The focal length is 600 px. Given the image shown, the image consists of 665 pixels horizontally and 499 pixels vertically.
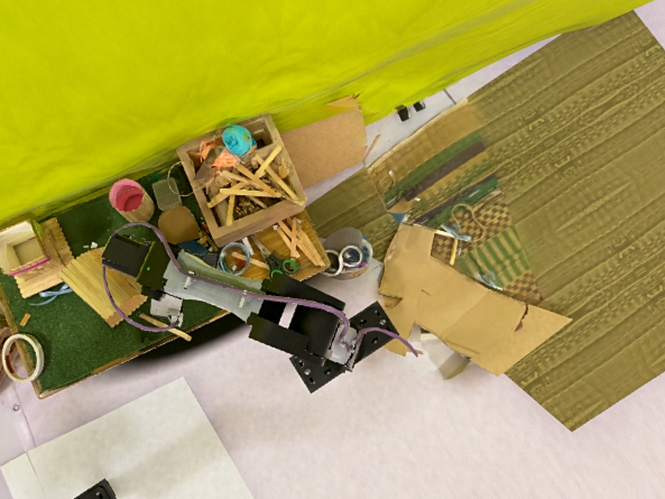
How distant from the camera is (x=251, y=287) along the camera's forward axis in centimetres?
77.9

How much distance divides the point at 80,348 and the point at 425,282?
2.639ft

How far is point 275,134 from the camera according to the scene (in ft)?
3.753

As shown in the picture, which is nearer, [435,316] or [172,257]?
[172,257]

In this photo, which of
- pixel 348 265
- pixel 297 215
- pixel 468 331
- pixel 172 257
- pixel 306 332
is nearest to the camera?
pixel 306 332

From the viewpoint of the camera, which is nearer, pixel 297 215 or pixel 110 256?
pixel 110 256

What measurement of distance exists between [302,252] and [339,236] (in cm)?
18.1

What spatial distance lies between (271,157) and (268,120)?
76 millimetres

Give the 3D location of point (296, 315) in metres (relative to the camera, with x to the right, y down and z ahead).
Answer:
(-0.048, 0.089, 0.806)

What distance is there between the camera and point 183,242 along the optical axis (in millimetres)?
1181

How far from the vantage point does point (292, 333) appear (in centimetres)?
76.7

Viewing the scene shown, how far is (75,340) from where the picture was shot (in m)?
1.142

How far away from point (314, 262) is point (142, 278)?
421 mm

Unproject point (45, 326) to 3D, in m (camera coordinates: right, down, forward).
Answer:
(-0.556, 0.150, 1.139)

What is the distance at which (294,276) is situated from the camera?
3.963 feet

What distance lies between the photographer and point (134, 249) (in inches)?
36.21

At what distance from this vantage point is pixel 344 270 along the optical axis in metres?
1.382
